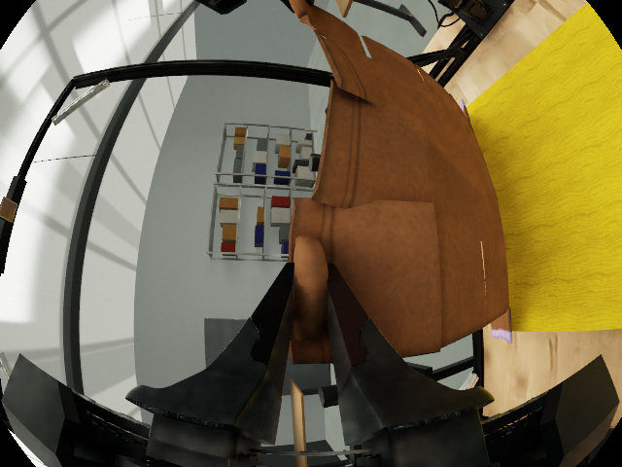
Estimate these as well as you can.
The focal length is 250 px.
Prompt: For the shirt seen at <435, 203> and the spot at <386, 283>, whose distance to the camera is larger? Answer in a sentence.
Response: I'd go with the shirt seen at <435, 203>.

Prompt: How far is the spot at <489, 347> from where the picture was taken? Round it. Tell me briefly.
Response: Close to 41 centimeters.

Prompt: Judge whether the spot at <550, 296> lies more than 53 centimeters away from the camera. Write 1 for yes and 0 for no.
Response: 0

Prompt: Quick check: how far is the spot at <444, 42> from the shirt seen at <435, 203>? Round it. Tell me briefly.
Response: 74 centimeters or so.

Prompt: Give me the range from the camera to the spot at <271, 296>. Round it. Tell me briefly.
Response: Roughly 8 centimeters from the viewpoint.

